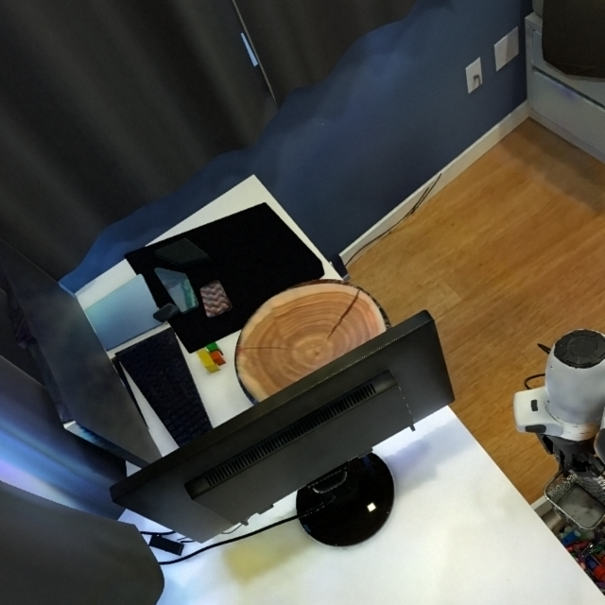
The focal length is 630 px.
Give the depth of the black mesh pen holder at x=575, y=508 relative to the camera. Reply in plain English. Along the camera's viewing axis, the black mesh pen holder at x=575, y=508 is 115 centimetres out.
Give the depth of the black keyboard at x=189, y=416 relative to the camera. Reply in plain English. Along the camera's viewing axis, the black keyboard at x=189, y=416 is 147 centimetres out.
Give the depth of the black monitor at x=184, y=482 relative to the camera. Reply in plain English. Along the camera's viewing axis, the black monitor at x=184, y=482 is 99 centimetres out.
Give the depth of the spot at pixel x=459, y=469 relative to the camera. Reply in plain English. Along the camera's viewing axis, the spot at pixel x=459, y=469 is 124 centimetres out.
Give the depth of the spot at pixel x=21, y=269 relative to the camera. Reply in plain English. Along the camera's viewing axis, the spot at pixel x=21, y=269 is 145 centimetres out.
Give the depth of the spot at pixel x=355, y=219 relative to the camera. Reply in plain English. Along the camera's viewing axis, the spot at pixel x=355, y=219 is 240 centimetres out.
For the spot at pixel x=399, y=452 and the spot at pixel x=454, y=284, whose distance to the camera is larger? Reply in plain English. Between the spot at pixel x=399, y=452 and the spot at pixel x=454, y=284, the more distant from the lens is the spot at pixel x=454, y=284.
